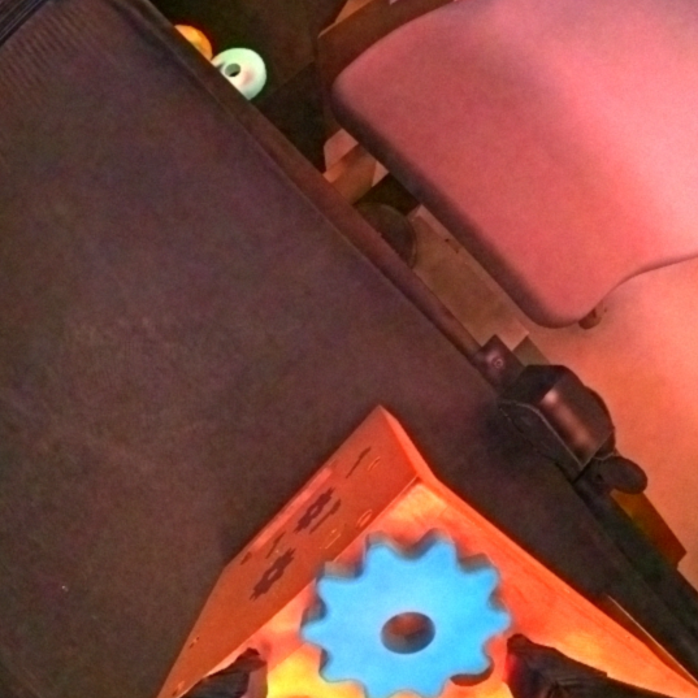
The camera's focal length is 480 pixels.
Query: What's the camera's distance to the light blue gear @ <346, 602>?
[A] 2.0 inches
[B] 4.1 inches
Result: B
Query: Looking at this photo, what's the depth of the spot at <523, 380>?
[A] 8.6 inches
[B] 2.7 inches
[C] 4.8 inches
[D] 1.5 inches
Result: A
Query: What's the depth to the spot at <95, 319>?
[A] 9.4 inches
[B] 44.2 inches
[C] 20.3 inches
[D] 4.3 inches
Result: A
Query: Camera-to-spot at <50, 87> range?
[A] 9.2 inches
[B] 18.9 inches
[C] 4.5 inches
Result: A
Query: I need to know: is the spot at <235, 234> over 5 inches from the camera?
[A] Yes
[B] No
Result: A
Query: What is the true 3D distance from the light blue gear @ <346, 602> to the spot at <92, 174>?
[A] 4.7 inches
[B] 21.4 inches
[C] 45.8 inches
[D] 10.0 inches
Result: D
Query: what depth is the spot at <234, 268> at
[A] 9.4 inches
[B] 19.3 inches
Result: A
Query: What's the distance from my viewpoint to the spot at <48, 342>?
[A] 9.4 inches
[B] 15.0 inches
[C] 23.9 inches
Result: A
